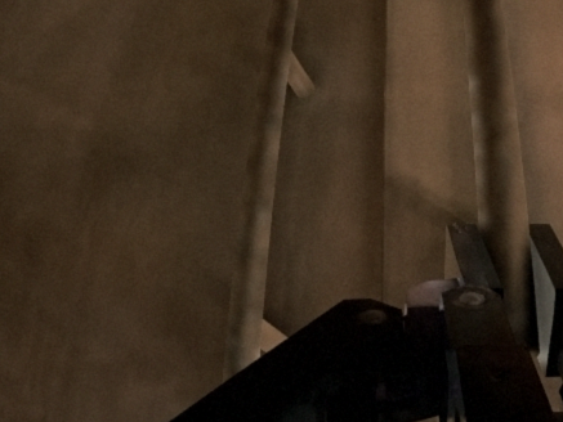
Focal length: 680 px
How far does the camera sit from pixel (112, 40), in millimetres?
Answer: 429
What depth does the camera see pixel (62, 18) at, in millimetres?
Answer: 483
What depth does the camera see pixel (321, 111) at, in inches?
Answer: 12.2
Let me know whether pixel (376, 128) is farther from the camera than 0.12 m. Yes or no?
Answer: yes
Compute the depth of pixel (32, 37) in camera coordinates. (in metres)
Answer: 0.492
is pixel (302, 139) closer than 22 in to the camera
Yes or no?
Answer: yes
